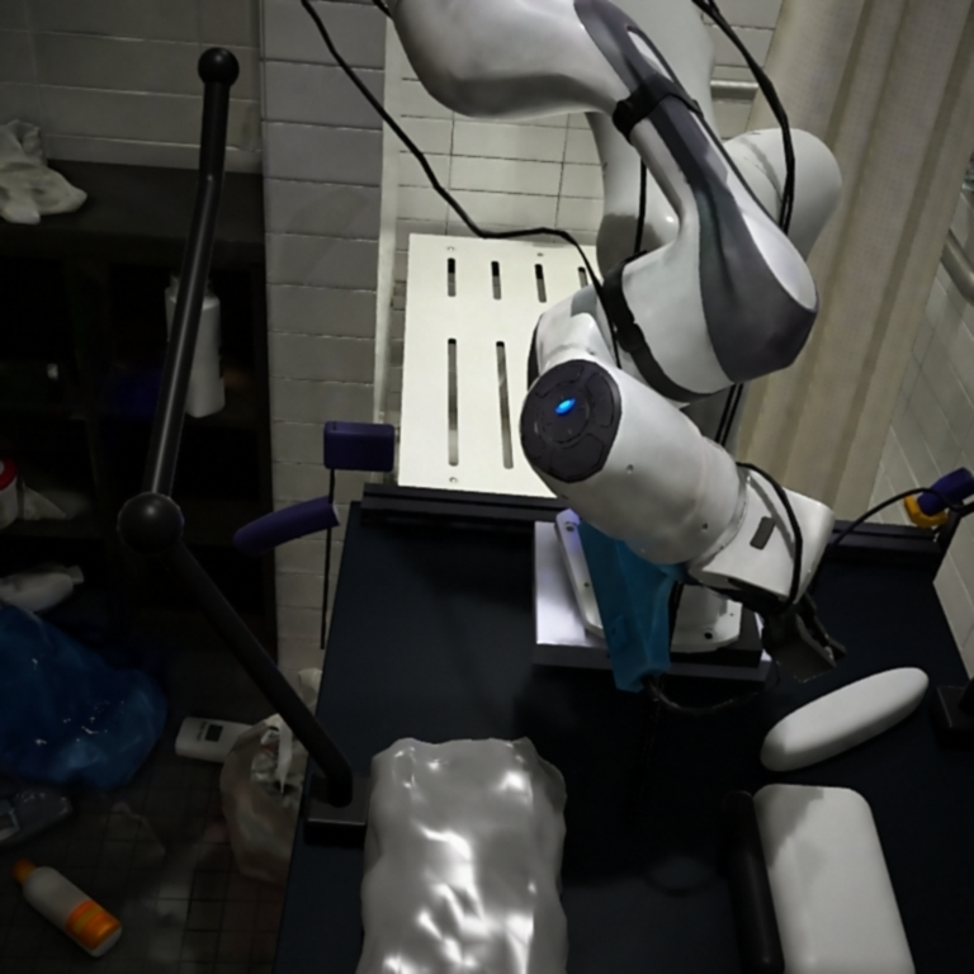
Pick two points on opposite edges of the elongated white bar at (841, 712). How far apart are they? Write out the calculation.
Physical size ≈ 4.8 cm
Edges: (832, 692), (856, 745)
Size in the image = √((856 − 832)² + (745 − 692)²) = 58 px
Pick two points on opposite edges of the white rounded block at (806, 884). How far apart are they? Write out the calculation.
Physical size ≈ 11.6 cm
Edges: (733, 896), (887, 872)
Size in the image = √((887 − 733)² + (896 − 872)²) = 156 px
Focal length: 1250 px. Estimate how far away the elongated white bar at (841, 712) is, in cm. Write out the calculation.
Distance from the camera = focal length × physical size / size in the image = 1250 × 4.8 / 58 = 103.4 cm
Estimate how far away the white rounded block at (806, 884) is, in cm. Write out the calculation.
Distance from the camera = focal length × physical size / size in the image = 1250 × 11.6 / 156 = 92.9 cm
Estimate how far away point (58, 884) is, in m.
1.84
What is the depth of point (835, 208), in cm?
102.6
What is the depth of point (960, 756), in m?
1.07
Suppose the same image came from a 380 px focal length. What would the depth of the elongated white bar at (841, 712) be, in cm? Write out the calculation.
Distance from the camera = focal length × physical size / size in the image = 380 × 4.8 / 58 = 31.4 cm
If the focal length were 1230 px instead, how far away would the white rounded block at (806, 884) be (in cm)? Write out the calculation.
Distance from the camera = focal length × physical size / size in the image = 1230 × 11.6 / 156 = 91.5 cm
